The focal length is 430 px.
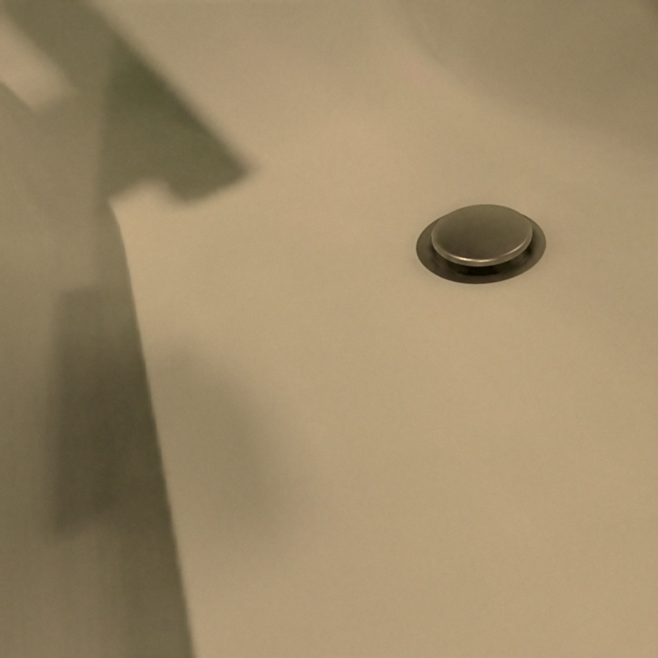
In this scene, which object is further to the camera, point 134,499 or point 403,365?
point 403,365

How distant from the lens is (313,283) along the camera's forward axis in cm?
21.5

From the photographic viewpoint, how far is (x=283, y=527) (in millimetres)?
131

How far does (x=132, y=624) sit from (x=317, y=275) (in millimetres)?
154

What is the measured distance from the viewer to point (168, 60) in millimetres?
322

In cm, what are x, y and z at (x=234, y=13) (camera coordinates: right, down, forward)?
(-7.1, -23.7, 32.7)

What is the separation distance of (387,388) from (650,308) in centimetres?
10.0

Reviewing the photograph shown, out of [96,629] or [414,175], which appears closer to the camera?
[96,629]

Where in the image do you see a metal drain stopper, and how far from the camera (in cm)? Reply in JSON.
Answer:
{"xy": [503, 256], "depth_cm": 20.4}

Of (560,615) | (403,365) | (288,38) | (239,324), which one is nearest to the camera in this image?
(560,615)

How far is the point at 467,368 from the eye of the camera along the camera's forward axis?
0.16 metres

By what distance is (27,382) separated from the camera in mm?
178

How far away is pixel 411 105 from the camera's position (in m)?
0.31

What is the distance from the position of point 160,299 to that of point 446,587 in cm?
17.9

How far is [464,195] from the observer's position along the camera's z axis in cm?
25.0

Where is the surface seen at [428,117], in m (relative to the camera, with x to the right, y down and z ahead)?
(0.067, -0.142, 0.292)

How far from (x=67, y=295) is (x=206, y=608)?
18.0 centimetres

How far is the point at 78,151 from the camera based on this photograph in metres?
0.31
